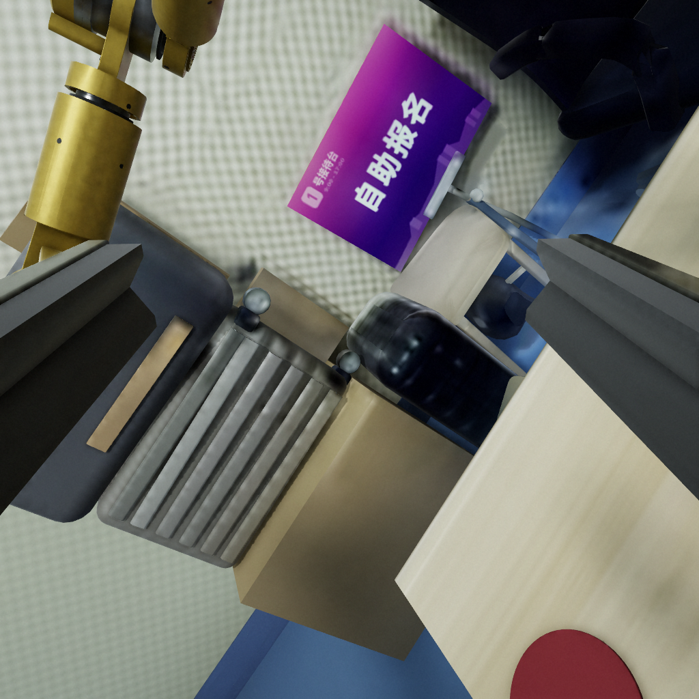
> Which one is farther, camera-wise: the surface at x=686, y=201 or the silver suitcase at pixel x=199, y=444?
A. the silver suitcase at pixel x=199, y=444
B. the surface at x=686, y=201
A
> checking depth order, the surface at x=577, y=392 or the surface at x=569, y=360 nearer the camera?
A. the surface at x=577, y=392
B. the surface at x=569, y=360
B
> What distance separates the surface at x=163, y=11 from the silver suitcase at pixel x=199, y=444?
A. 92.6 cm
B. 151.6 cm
A
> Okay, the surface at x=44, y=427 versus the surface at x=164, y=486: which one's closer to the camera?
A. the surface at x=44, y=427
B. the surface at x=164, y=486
A
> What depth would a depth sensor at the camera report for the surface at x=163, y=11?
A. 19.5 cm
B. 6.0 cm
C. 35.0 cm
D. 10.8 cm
C
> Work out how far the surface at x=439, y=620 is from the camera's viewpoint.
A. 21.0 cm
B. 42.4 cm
B
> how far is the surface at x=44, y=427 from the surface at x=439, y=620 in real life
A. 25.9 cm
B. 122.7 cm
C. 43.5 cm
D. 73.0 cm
C
